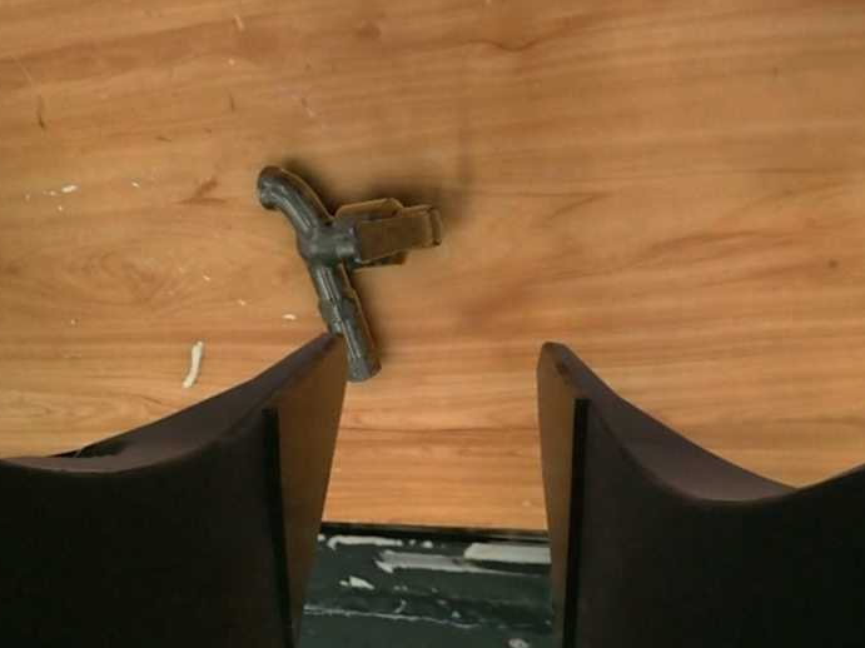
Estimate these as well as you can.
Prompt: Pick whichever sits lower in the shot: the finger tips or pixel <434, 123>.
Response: the finger tips

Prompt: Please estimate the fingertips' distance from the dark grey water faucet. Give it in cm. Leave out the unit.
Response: 10.8

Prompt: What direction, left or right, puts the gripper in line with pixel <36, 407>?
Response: left

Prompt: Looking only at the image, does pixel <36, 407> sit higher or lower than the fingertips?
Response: lower

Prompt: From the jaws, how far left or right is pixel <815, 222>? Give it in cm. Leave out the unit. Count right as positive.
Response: 14.5

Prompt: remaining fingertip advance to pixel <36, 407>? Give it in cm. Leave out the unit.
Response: 10.3

